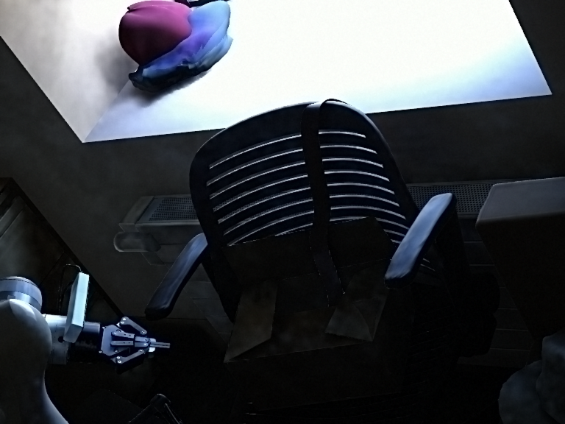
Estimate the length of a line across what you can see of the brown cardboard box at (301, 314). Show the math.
Actual size ≈ 34.3 cm
Edges: (233, 324), (413, 300)
Size in pixels = √((413 - 233)² + (324 - 300)²) = 182 px
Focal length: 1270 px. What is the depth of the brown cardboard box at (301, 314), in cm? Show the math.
Distance = focal length × actual size / size in pixels = 1270 × 34.3 / 182 = 239.3 cm
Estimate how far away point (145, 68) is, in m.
2.878
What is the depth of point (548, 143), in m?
2.218
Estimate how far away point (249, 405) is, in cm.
243.6
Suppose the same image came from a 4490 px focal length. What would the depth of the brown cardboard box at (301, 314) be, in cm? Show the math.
Distance = focal length × actual size / size in pixels = 4490 × 34.3 / 182 = 846.2 cm
